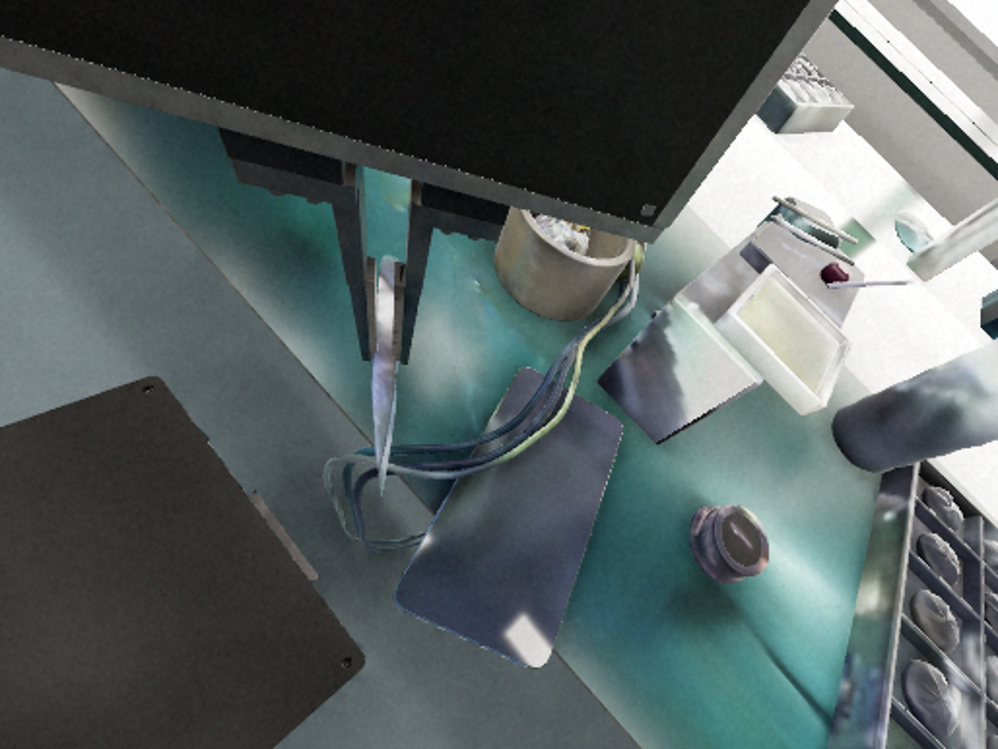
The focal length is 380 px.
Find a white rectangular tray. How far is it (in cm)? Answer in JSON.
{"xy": [793, 336], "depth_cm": 20.6}
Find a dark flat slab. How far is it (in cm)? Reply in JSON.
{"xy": [476, 550], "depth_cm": 18.3}
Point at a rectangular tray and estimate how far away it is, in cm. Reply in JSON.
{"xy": [806, 400], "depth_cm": 18.7}
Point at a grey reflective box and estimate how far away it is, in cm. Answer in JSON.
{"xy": [692, 367], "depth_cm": 21.0}
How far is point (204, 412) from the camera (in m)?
0.820
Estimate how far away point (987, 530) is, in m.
0.347
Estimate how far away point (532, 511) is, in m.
0.202
